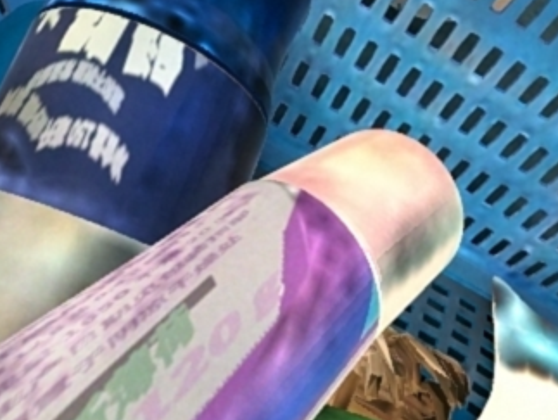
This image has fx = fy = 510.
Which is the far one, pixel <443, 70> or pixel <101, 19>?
pixel <443, 70>
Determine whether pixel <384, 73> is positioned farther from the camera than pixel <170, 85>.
Yes.
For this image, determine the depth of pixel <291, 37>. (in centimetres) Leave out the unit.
11.0
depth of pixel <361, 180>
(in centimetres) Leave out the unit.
7.6
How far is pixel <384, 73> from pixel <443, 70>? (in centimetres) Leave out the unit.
8.4
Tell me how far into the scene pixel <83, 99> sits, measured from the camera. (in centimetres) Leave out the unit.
7.8
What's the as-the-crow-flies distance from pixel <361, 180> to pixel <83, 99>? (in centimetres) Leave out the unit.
4.4
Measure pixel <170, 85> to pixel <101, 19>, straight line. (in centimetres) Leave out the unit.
1.5
